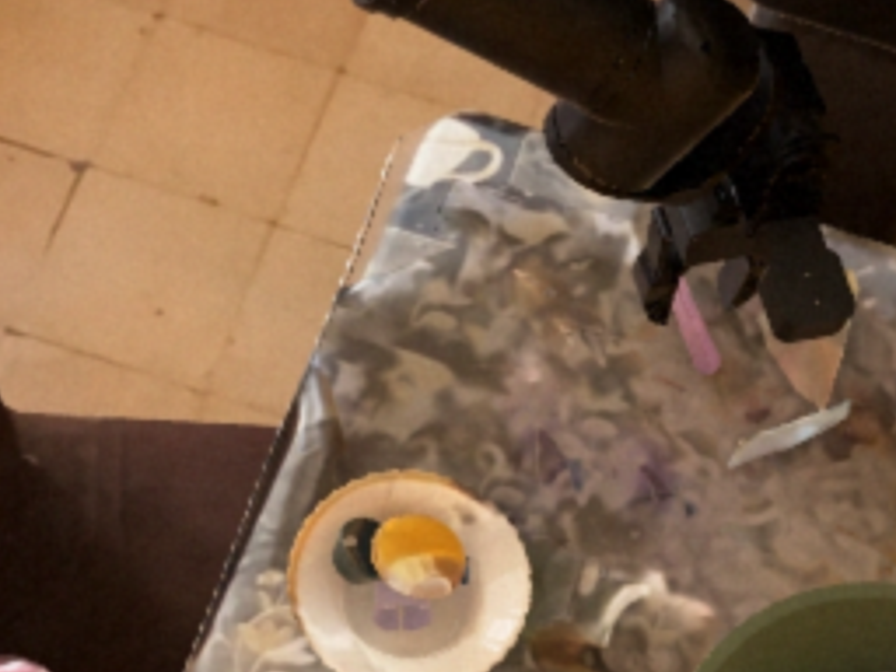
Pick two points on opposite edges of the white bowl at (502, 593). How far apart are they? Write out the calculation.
True span ≈ 15.6 cm
Edge pixels: (290, 559), (528, 606)
Apparent span = √((528 - 290)² + (606 - 559)²) = 243 px
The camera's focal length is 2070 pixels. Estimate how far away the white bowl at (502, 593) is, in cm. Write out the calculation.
Distance = focal length × true span / apparent span = 2070 × 15.6 / 243 = 132.9 cm
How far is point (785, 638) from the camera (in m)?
1.31
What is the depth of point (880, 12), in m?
1.44
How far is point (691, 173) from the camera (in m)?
1.27
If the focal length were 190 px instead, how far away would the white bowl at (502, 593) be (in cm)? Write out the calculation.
Distance = focal length × true span / apparent span = 190 × 15.6 / 243 = 12.2 cm
